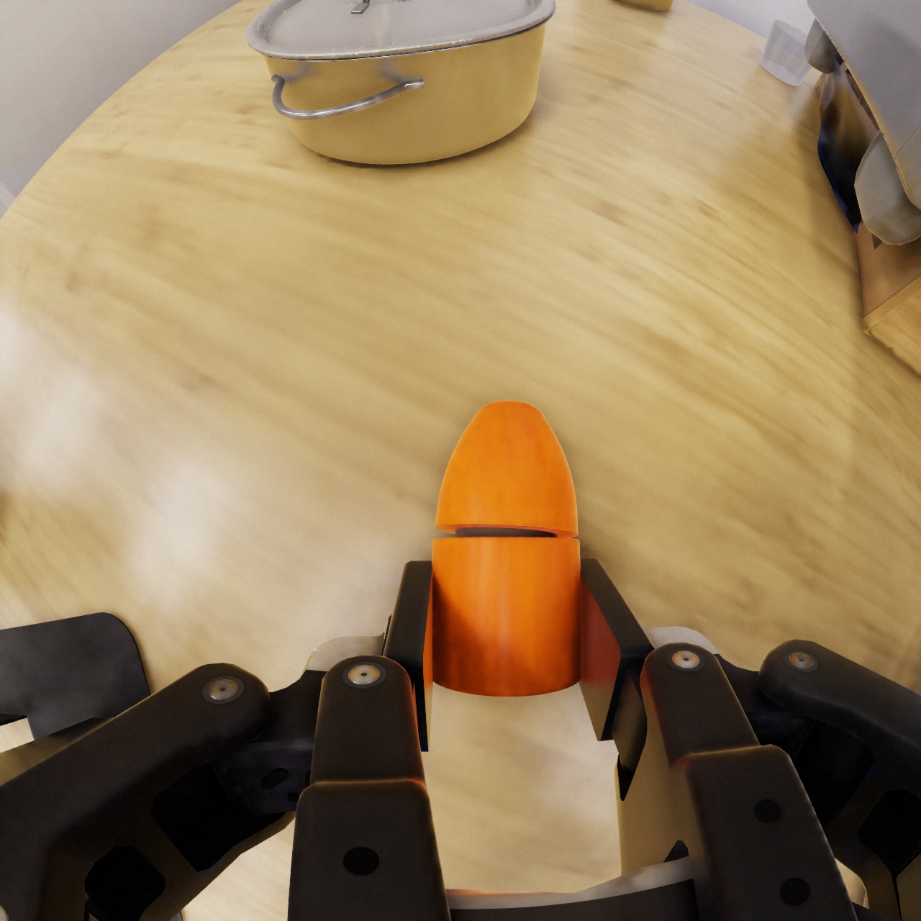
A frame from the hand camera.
[request] Figure out the three-component gripper-frame offset to the small clear cup @ [773, 58]. Use millimetres.
[reply] 212 mm right / 294 mm up / 137 mm forward
